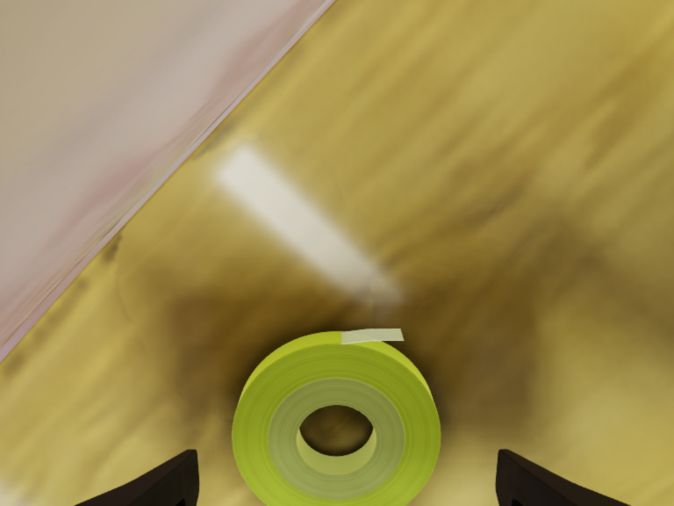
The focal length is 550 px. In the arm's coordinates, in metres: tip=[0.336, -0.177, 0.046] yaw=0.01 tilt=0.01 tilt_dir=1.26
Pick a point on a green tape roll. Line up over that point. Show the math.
Green tape roll: at (369, 379)
Where the gripper would land: (345, 418)
Offset right in the picture ~ 0.007 m
Offset up in the picture ~ 0.020 m
Picture right, in the arm's axes = (cos(yaw), sin(yaw)) = (cos(0.01), sin(0.01)) = (1.000, 0.010)
Picture up, in the arm's axes = (-sin(yaw), cos(yaw)) = (-0.010, 1.000)
Move = offset right * picture right + offset up * picture up = 0.007 * (1.000, 0.010) + 0.020 * (-0.010, 1.000) = (0.007, 0.020) m
Goal = tip + move = (0.336, -0.177) + (0.007, 0.020) = (0.343, -0.157) m
Distance to move = sqrt(0.007**2 + 0.020**2) = 0.021 m
Lined up before moving (within 0.02 m)? 0.021 >= 0.02, so no
